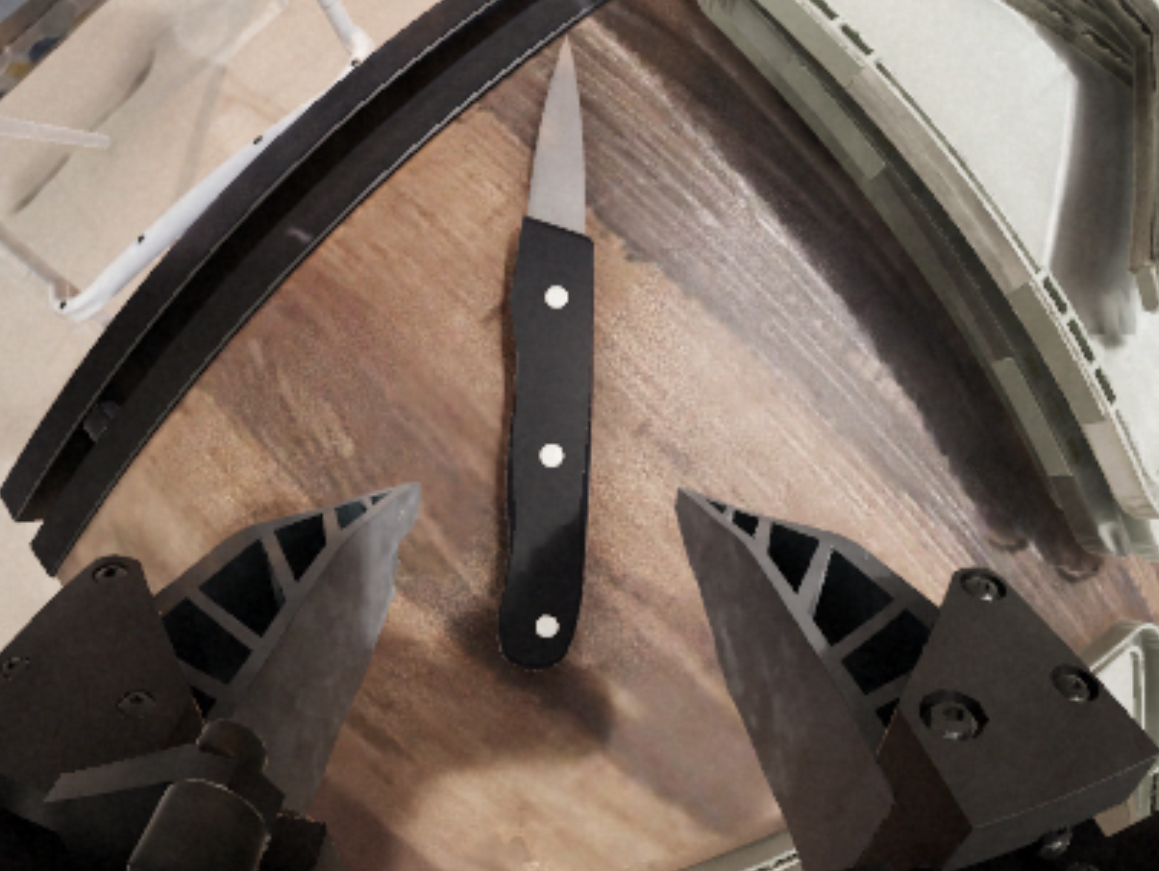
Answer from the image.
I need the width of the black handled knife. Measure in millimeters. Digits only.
20

